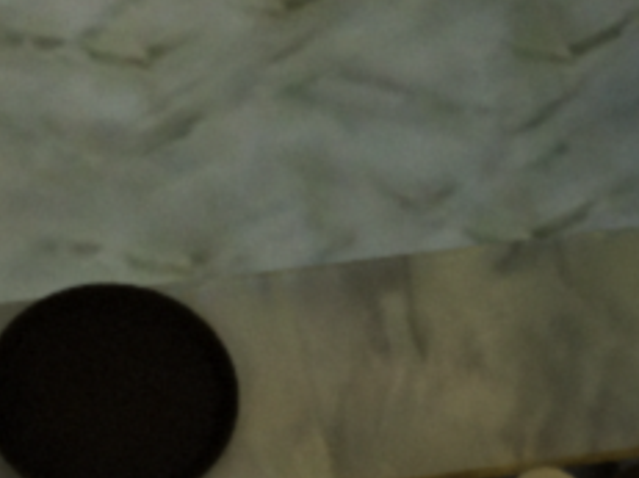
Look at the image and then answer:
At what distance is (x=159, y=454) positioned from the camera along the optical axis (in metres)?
2.62

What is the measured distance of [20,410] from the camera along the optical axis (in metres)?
2.63

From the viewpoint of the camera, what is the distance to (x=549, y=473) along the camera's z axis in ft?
8.93

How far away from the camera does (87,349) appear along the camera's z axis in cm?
269.8
